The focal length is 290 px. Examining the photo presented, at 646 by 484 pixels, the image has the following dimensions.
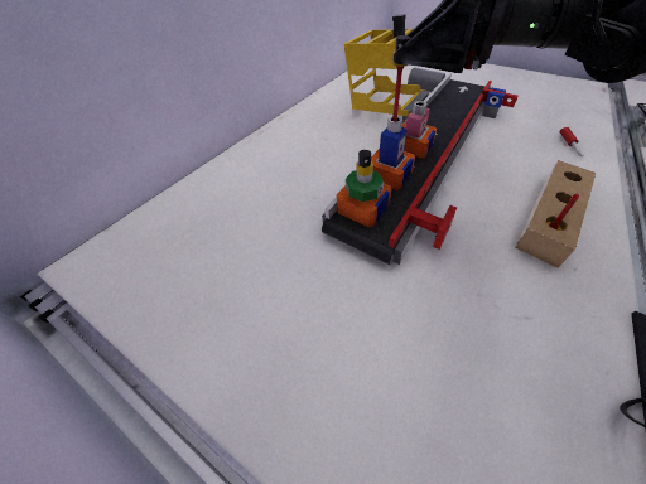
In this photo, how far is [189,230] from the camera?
475mm

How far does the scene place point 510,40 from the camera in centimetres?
25.2

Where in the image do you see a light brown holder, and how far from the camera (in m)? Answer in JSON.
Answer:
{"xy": [562, 183], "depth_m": 0.394}

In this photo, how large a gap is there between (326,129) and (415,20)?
65.5 cm

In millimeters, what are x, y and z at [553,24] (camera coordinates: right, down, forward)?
(234, -219, 227)

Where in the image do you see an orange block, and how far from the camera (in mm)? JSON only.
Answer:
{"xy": [346, 204], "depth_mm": 395}

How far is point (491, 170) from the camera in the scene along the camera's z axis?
0.488 m

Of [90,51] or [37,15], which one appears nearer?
[37,15]

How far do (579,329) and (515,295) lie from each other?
0.071m

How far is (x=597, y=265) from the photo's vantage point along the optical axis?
0.359 meters

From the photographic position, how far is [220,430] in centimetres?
31.8

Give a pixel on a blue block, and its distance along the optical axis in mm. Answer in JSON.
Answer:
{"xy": [394, 153], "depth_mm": 407}

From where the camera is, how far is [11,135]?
355mm

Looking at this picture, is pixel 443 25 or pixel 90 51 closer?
pixel 443 25

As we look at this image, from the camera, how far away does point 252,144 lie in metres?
0.605

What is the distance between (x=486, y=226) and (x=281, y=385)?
1.149ft

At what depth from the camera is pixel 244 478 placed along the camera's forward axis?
0.308m

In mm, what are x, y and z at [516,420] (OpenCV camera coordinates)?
(191, 163, 285)

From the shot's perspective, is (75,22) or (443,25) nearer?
(443,25)

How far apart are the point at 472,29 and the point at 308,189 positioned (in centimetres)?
33.4
